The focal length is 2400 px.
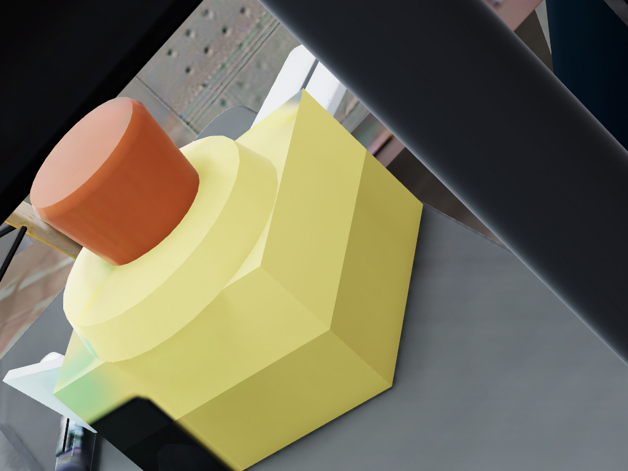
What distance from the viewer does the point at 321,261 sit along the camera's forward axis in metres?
0.638

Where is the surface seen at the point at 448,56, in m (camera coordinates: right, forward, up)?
(0.025, 0.437, 0.033)

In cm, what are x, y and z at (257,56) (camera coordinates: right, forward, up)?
(-5.2, 221.9, 16.6)

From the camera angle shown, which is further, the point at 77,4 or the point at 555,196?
the point at 77,4

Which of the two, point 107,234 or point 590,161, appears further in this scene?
point 107,234

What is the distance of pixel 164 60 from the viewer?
2191mm

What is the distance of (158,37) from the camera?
103.6cm

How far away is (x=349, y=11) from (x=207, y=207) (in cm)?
20.3

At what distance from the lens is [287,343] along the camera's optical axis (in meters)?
0.632

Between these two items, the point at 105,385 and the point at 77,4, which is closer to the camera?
the point at 105,385

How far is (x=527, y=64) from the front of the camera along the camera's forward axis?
44.8 cm

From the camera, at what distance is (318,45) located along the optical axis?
43.8cm

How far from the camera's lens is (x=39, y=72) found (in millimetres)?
1021

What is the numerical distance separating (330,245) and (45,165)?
0.080 m

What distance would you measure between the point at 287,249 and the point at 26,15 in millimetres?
413

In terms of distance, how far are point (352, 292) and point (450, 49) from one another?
21.2 cm

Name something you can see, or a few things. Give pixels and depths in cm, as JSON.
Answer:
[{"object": "emergency stop box", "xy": [200, 311], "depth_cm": 62.8}]

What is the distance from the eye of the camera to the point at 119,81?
1035 millimetres
